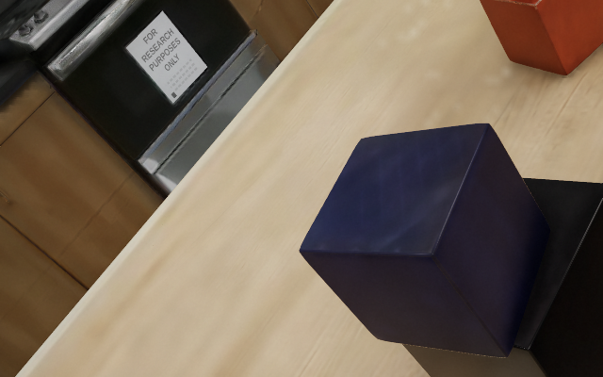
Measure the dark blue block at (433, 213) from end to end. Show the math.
True size ≈ 7.5 cm
Endpoints: (391, 342), (463, 124)
Apparent size = √((463 - 391)² + (342 - 124)²) = 230 px
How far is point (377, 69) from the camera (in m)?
0.52
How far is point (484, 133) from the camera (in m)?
0.20
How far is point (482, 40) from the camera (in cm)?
46.3
